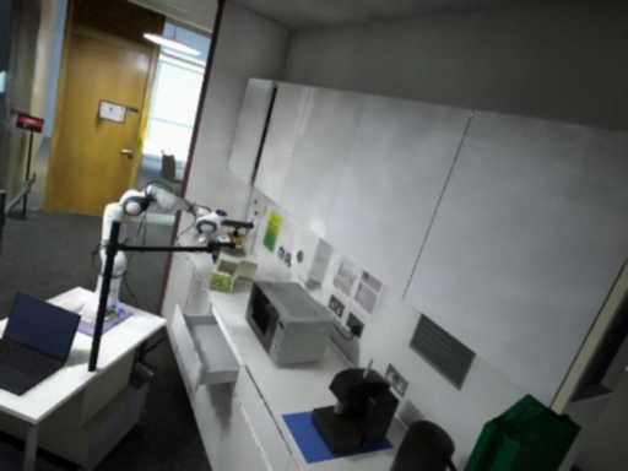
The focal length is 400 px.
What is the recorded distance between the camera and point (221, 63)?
10.024 feet

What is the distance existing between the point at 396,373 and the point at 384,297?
36.8 centimetres

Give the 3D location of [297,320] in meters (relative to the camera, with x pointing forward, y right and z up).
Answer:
(1.960, -0.081, -0.416)

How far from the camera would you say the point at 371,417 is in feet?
5.240

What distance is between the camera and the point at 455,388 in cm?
164.2

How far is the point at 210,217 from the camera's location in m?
2.288

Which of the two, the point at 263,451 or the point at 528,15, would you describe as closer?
the point at 528,15

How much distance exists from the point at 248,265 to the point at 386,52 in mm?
1609

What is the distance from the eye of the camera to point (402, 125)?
1.634m

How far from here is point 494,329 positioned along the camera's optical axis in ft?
3.999

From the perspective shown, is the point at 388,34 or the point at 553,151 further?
the point at 388,34

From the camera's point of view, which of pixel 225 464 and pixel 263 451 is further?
pixel 225 464

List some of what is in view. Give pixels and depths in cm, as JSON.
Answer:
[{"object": "cabinet door", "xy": [290, 118], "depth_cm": 250.0}, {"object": "wall cupboard door", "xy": [389, 149], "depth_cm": 168.7}, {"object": "microwave", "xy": [274, 313], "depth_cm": 202.9}, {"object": "laptop", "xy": [37, 320], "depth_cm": 181.7}]

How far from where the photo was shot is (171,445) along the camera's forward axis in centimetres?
246.3

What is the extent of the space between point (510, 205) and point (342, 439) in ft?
3.481

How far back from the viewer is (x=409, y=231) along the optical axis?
1554 mm

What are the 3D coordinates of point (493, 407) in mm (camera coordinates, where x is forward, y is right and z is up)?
(1497, 669, -642)

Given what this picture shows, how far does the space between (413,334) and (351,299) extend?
0.489 metres
